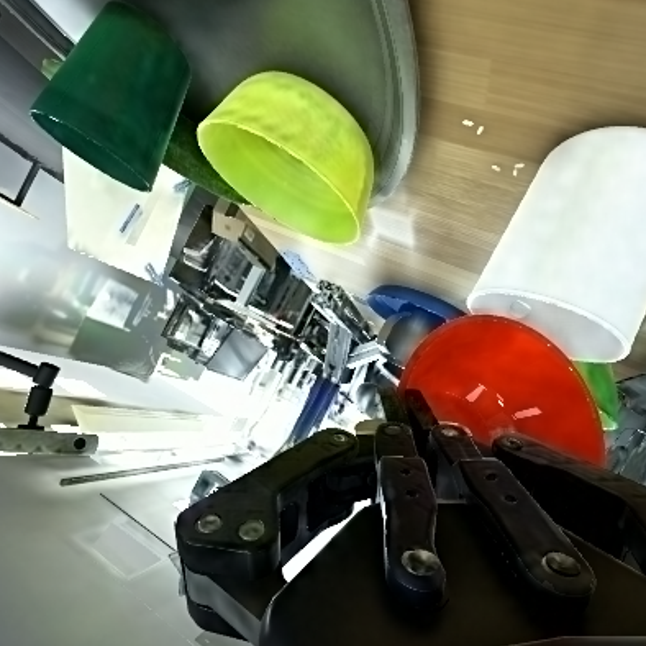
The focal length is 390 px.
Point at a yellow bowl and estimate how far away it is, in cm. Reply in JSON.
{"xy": [248, 135], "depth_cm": 27.9}
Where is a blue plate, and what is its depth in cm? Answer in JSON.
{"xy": [391, 304], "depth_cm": 60.2}
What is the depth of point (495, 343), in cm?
20.4
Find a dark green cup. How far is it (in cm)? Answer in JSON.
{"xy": [113, 125], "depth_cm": 22.9}
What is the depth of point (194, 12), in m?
0.214
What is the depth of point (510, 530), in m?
0.080
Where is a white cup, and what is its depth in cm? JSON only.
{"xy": [589, 194], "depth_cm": 15.7}
